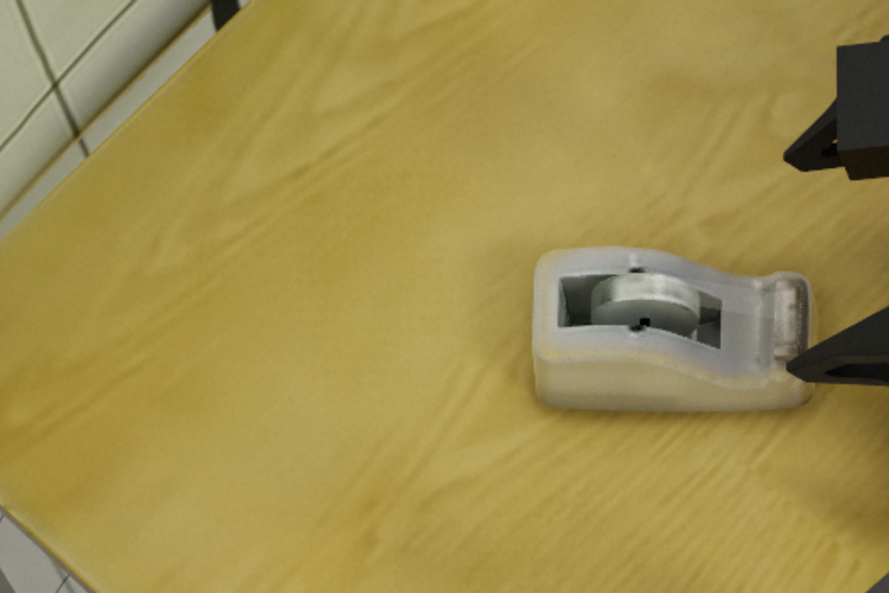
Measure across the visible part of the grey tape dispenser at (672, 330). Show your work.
Physical size ≈ 11.7 cm
Edges: (532, 325), (816, 336)
Size in pixels = √((816 - 532)² + (336 - 325)²) = 284 px
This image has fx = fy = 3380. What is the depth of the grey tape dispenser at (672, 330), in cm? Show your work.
Distance from the camera = focal length × physical size / size in pixels = 3380 × 11.7 / 284 = 139.2 cm
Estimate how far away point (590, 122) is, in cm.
146.8
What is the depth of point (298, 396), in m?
1.425
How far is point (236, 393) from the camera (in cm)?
142.8
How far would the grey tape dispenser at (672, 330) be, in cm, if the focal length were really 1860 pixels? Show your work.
Distance from the camera = focal length × physical size / size in pixels = 1860 × 11.7 / 284 = 76.6 cm
